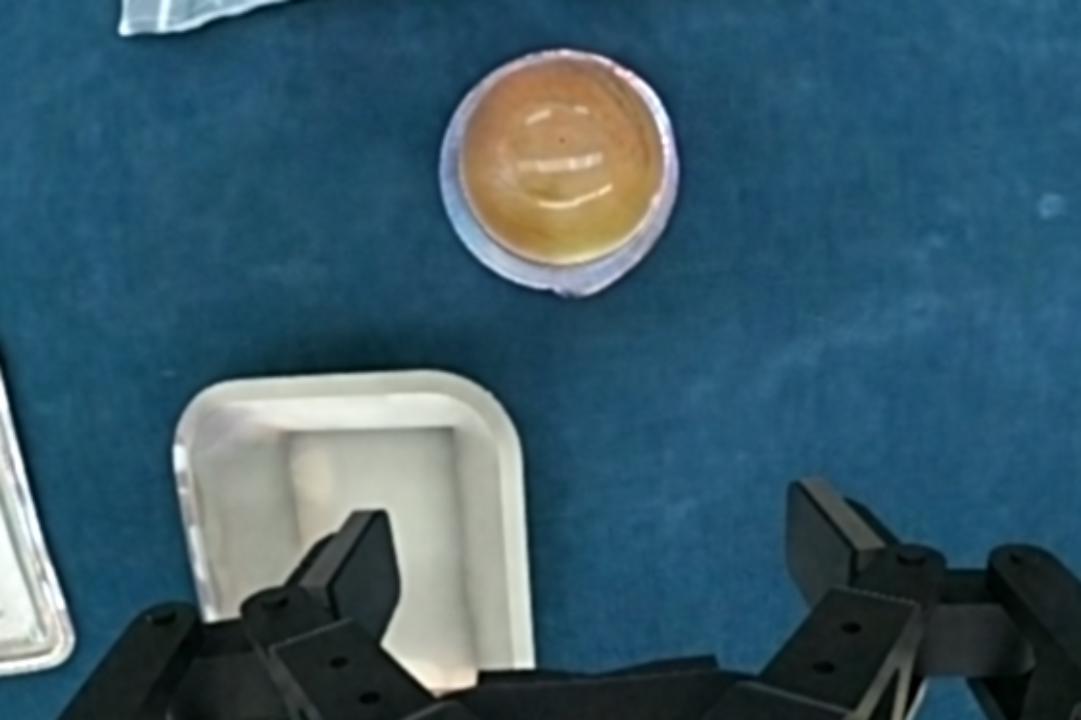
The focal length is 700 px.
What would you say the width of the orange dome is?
9.0cm

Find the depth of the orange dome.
20.3cm

